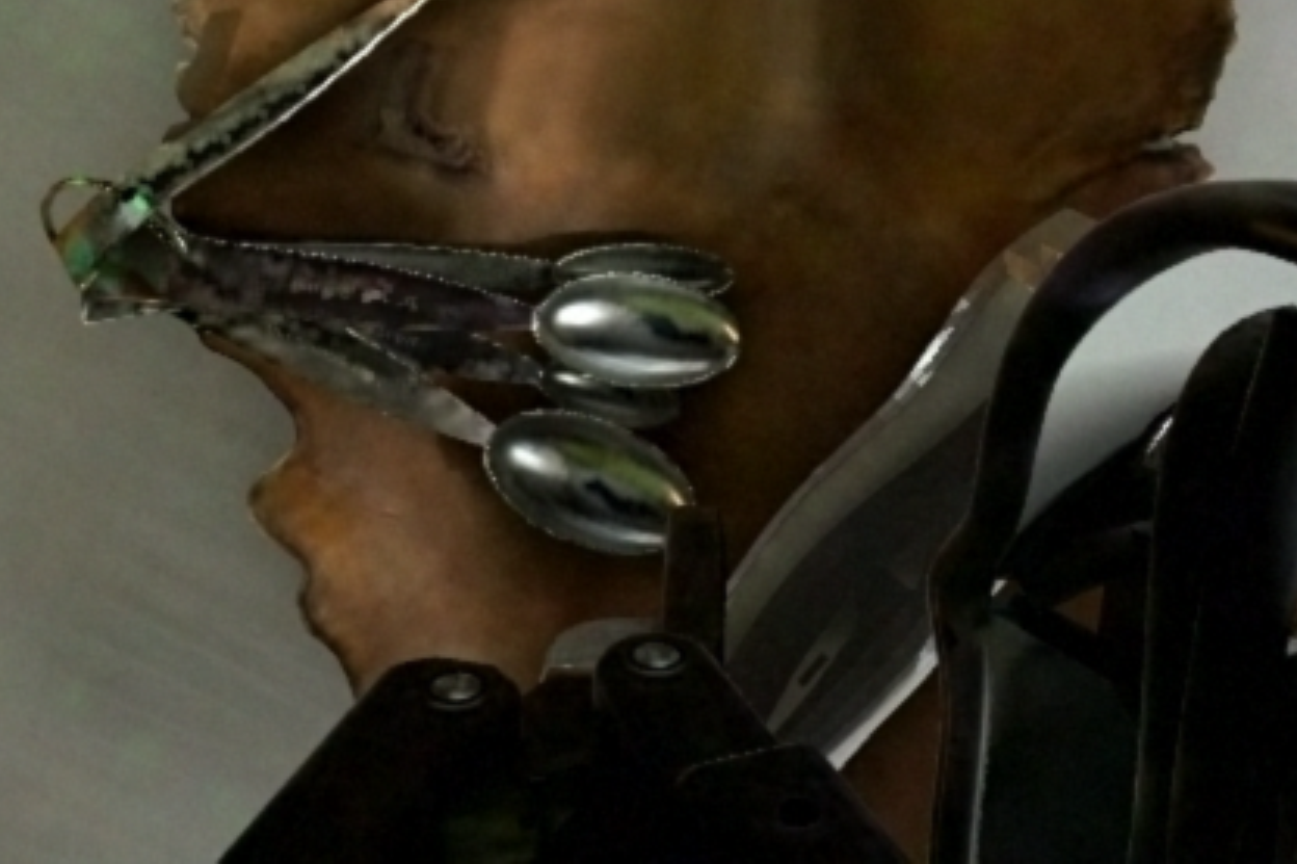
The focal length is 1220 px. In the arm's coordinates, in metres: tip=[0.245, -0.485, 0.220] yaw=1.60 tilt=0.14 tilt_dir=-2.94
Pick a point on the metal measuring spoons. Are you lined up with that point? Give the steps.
Metal measuring spoons: at (637, 350)
Going straight down, the gripper lands at: (825, 403)
Error right in the picture: about -0.045 m
Error up in the picture: about 0.012 m
Picture right, in the arm's axes = (cos(yaw), sin(yaw)) = (cos(1.60), sin(1.60)) = (-0.029, 1.000)
Picture up, in the arm's axes = (-sin(yaw), cos(yaw)) = (-1.000, -0.029)
Move = error right * picture right + error up * picture up = -0.045 * (-0.029, 1.000) + 0.012 * (-1.000, -0.029) = (-0.011, -0.045) m
Target = tip + move = (0.245, -0.485) + (-0.011, -0.045) = (0.234, -0.530) m
Length of the move = sqrt((-0.011)^2 + (-0.045)^2) = 0.046 m
Lined up (within 0.02 m)? 0.046 >= 0.02, so no
